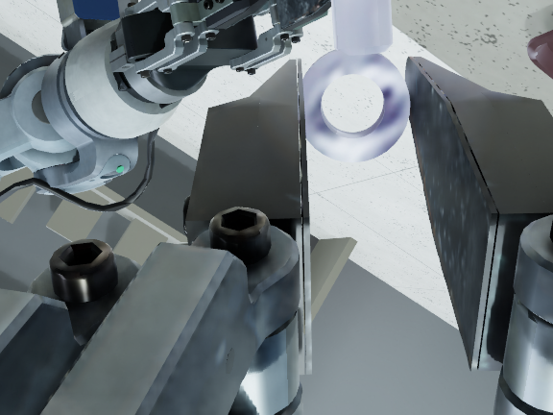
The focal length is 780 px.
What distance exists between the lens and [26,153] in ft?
1.92

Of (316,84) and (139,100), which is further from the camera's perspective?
(139,100)

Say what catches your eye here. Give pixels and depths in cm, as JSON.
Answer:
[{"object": "silver ring spanner", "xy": [369, 37], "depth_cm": 12.1}]

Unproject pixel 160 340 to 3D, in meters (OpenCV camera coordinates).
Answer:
(-0.007, 0.008, 0.048)

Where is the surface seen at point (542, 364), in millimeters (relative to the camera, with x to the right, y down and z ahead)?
(24, 14, 70)

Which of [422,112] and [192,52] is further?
[192,52]

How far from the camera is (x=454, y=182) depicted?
91 millimetres

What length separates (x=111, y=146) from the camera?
21.85 inches

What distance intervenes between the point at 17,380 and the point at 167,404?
1.1 cm

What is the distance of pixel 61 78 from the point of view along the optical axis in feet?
1.75

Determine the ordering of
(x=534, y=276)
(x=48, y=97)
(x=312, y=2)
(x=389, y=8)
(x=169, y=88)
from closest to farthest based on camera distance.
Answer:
(x=534, y=276) → (x=389, y=8) → (x=312, y=2) → (x=169, y=88) → (x=48, y=97)

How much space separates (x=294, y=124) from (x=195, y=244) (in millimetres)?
28

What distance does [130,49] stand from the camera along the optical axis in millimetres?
440

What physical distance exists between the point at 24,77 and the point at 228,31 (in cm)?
19.3

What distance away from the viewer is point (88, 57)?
50.3 cm

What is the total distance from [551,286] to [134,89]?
447 mm

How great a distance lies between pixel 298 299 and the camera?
0.07m

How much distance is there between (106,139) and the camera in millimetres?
552
